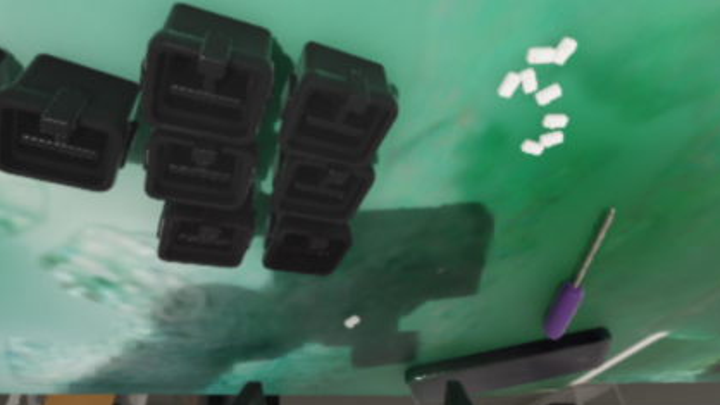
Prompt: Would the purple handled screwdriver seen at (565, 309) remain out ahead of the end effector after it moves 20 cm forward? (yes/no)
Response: no

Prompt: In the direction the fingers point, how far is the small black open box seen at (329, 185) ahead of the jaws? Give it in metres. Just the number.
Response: 0.061

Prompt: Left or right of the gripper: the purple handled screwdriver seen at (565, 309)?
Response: right

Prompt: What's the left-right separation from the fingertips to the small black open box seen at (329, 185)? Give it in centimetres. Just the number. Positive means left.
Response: 1.2

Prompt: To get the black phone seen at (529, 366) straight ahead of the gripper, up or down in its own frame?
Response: down

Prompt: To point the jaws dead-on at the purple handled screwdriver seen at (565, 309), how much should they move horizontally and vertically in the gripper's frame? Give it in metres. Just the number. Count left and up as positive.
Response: (-0.121, -0.113)

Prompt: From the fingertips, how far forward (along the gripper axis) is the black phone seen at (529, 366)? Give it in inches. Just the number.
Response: 5.9

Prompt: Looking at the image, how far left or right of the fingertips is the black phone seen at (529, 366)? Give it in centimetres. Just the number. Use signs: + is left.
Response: -12.2

